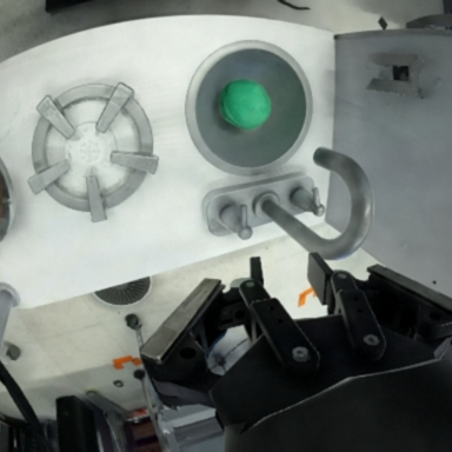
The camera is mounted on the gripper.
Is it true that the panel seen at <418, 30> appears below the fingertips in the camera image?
no
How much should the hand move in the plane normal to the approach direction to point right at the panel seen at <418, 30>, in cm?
14.9 centimeters to the right and 22.7 centimeters up
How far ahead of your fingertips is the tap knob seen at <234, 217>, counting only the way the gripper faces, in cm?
10.2 centimeters
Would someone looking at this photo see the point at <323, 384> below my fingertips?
yes
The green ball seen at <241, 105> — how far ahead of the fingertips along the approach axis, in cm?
12.3 centimeters
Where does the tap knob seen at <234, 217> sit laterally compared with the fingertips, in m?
0.037 meters to the left
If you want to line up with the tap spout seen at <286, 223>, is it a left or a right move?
right
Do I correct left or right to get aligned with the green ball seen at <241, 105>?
left
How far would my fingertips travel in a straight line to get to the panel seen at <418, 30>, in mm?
274 millimeters
